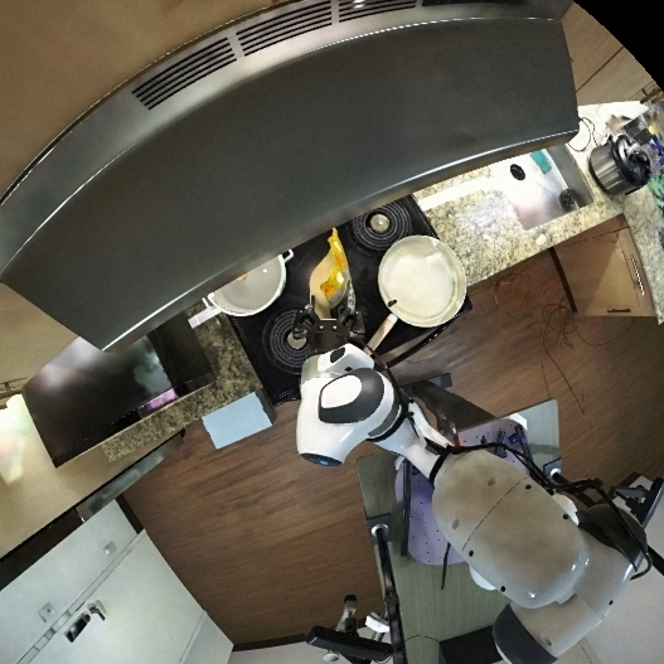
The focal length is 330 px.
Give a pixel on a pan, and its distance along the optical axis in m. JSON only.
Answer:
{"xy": [434, 284], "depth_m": 1.059}

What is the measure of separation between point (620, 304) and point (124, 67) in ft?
7.29

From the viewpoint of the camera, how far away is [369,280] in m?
1.08

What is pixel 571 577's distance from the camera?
0.608ft

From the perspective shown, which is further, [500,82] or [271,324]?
[271,324]

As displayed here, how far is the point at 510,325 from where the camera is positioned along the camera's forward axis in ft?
6.52

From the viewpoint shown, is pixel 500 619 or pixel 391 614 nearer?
pixel 500 619

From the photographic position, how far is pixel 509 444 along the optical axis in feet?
2.88

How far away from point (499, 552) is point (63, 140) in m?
0.50

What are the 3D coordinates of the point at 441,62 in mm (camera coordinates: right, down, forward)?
(121, -271, 251)

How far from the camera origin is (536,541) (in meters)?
0.21

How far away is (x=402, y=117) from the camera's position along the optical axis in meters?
0.27

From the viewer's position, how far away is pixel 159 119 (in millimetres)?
224

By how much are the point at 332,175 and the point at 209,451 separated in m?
2.09

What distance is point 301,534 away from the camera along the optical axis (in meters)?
1.99

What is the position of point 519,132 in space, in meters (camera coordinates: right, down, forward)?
(0.213, -0.223, 0.289)

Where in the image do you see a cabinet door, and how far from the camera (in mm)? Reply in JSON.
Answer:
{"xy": [605, 266], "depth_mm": 1471}

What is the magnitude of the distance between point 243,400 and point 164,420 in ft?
2.36

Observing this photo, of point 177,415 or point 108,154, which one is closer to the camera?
point 108,154
